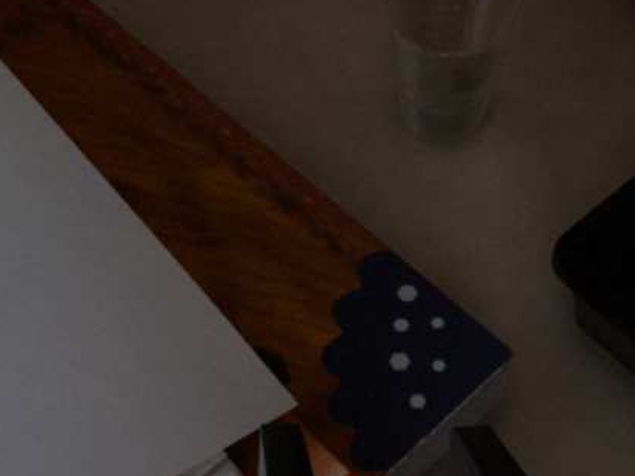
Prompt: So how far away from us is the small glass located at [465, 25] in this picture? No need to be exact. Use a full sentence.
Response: Judging by eye, the small glass located at [465, 25] is 16 inches from the camera.

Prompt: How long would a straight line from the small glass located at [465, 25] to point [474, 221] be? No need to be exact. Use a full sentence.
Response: The vector from the small glass located at [465, 25] to point [474, 221] has a length of 3 inches.

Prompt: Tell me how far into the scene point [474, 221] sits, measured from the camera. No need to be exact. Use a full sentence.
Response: In this image, the depth of point [474, 221] is roughly 16 inches.

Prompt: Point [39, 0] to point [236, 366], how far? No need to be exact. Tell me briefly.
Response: Straight-line distance, point [39, 0] to point [236, 366]: 9 inches.

